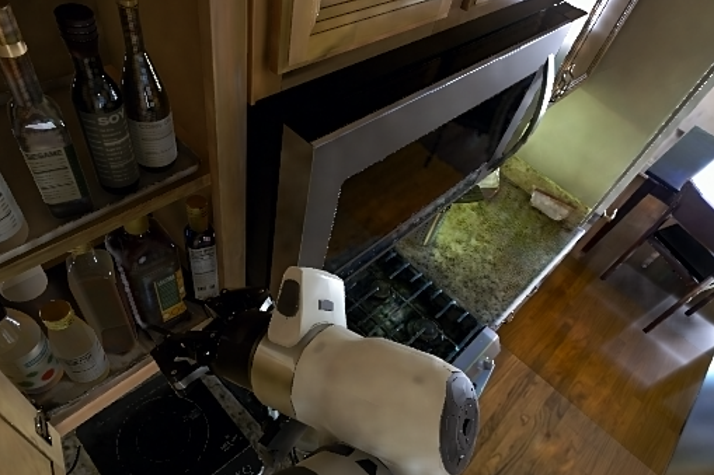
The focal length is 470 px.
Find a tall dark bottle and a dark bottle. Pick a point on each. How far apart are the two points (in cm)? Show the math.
Tall dark bottle: pixel (54, 149), depth ≈ 43.8 cm
Dark bottle: pixel (89, 88), depth ≈ 43.6 cm
Gap in the image plane ≈ 6.5 cm
Depth gap = 43.8 - 43.6 = 0.2 cm
Straight-line distance = √(gap in the image plane² + depth gap²) = √(6.5² + 0.2²) = 6.5 cm
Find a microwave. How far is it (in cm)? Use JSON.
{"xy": [331, 229], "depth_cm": 67.4}
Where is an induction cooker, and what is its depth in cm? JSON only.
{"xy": [180, 447], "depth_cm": 110.4}
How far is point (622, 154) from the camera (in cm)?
173.8
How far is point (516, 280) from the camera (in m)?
1.738
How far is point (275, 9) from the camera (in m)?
0.458
